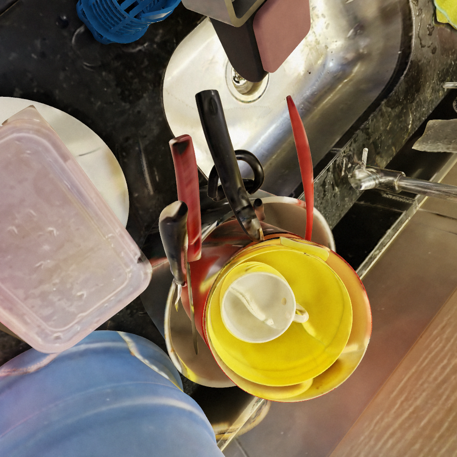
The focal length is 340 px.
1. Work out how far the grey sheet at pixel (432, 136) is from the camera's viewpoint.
The range from the camera to the grey sheet at pixel (432, 136) is 53.8 cm.
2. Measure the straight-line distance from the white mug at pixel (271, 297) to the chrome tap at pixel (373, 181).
Going straight from the white mug at pixel (271, 297) to the chrome tap at pixel (373, 181) covers 28.2 cm.
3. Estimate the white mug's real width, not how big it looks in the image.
The white mug has a width of 8.3 cm.
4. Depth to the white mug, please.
The scene depth at the white mug is 42.1 cm.
